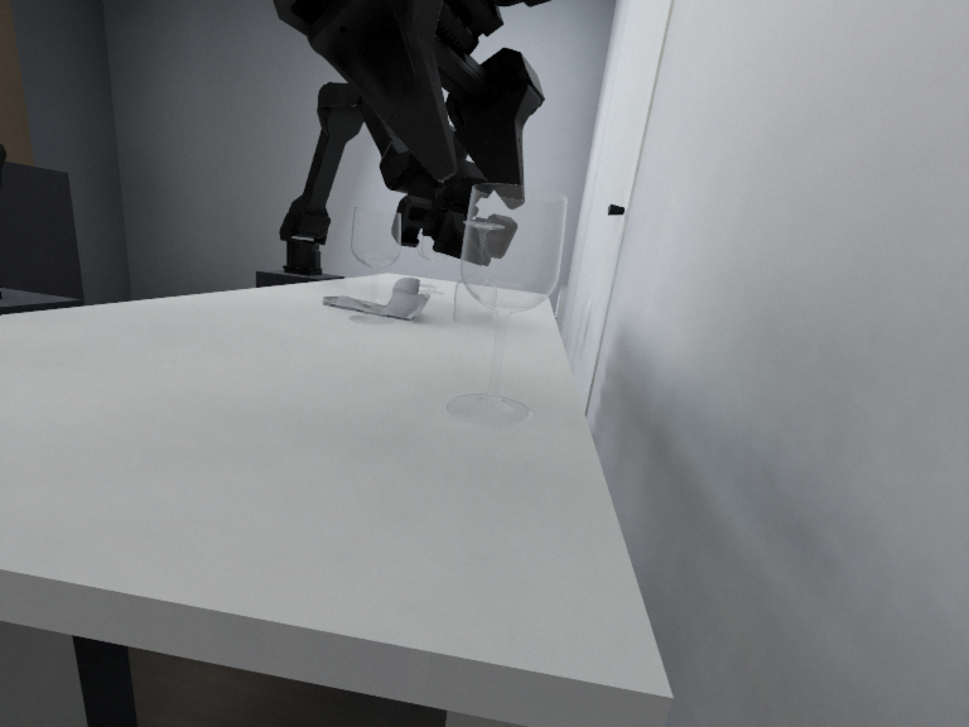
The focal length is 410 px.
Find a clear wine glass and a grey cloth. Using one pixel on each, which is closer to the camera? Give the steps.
Clear wine glass: pixel (501, 259), depth ≈ 21.1 cm
Grey cloth: pixel (406, 292), depth ≈ 55.8 cm
Compare the depths: 21.1 < 55.8
Closer: clear wine glass
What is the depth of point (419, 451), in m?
0.20
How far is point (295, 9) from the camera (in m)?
0.17
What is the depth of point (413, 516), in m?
0.15
